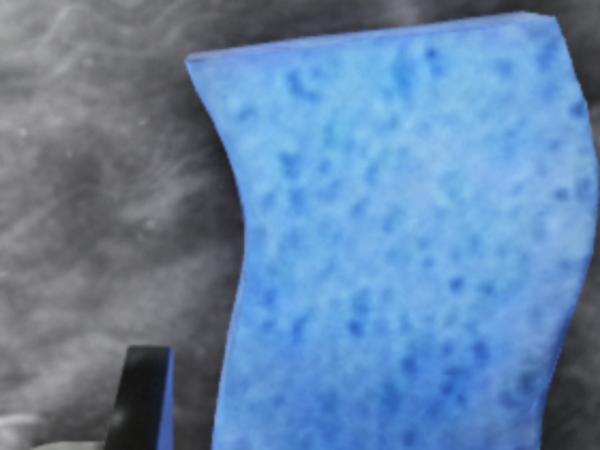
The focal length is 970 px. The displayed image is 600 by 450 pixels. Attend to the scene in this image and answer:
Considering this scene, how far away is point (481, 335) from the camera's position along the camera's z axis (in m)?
0.199

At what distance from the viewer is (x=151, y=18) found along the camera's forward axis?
0.201m

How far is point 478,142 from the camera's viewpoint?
0.188 meters

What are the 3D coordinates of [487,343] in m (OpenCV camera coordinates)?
(0.037, 0.024, 0.199)

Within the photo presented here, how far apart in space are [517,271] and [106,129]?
9.0cm

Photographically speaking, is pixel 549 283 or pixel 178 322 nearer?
pixel 549 283

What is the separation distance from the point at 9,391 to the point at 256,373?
65 mm

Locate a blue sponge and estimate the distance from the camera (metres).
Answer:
(406, 245), 0.193 metres

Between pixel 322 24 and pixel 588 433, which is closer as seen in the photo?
pixel 322 24

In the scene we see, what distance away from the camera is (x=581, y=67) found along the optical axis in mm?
209

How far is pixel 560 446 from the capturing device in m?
0.234

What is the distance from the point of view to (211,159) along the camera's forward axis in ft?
0.691

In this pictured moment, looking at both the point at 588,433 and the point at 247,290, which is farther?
the point at 588,433

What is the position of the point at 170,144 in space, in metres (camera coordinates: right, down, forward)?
(-0.028, -0.017, 0.209)

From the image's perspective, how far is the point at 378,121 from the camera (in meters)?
0.186

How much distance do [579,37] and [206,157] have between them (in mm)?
82

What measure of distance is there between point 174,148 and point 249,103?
0.032 metres

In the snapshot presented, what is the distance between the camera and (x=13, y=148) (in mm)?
208
